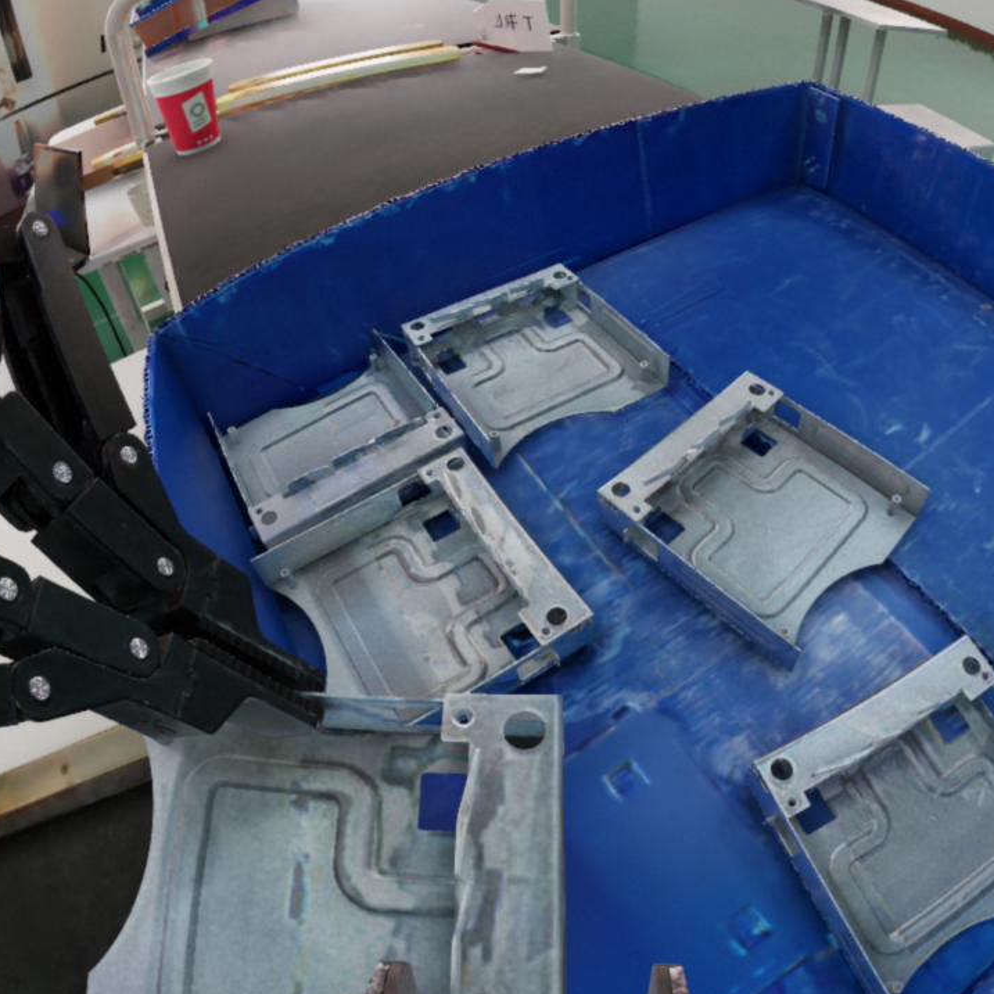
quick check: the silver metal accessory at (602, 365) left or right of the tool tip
right

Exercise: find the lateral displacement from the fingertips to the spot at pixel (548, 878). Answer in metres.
right by 0.002

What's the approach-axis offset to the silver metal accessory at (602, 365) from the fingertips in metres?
0.330

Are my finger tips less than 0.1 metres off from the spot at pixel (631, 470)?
No.

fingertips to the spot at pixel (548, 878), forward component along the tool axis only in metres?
0.027

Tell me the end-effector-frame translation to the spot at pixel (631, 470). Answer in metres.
right by 0.036; up by 0.037; forward by 0.237

